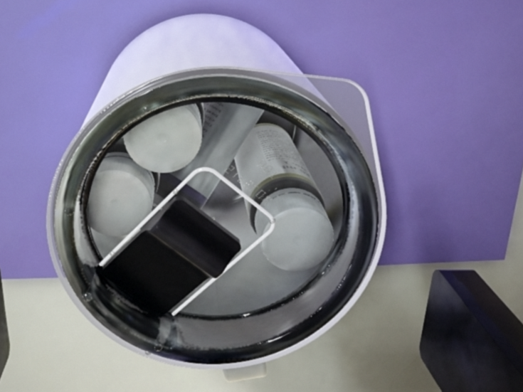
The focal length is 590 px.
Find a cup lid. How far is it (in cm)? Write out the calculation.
Pixel: (223, 269)
Opposite edges: (46, 217), (386, 217)
Span in the image = 386 - 46 = 340 px
Actual span ≈ 8.5 cm
Depth = focal length × actual span / span in the image = 590 × 8.5 / 340 = 14.8 cm
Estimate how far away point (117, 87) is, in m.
0.15
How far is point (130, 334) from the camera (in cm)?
16.0
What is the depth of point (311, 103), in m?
0.14
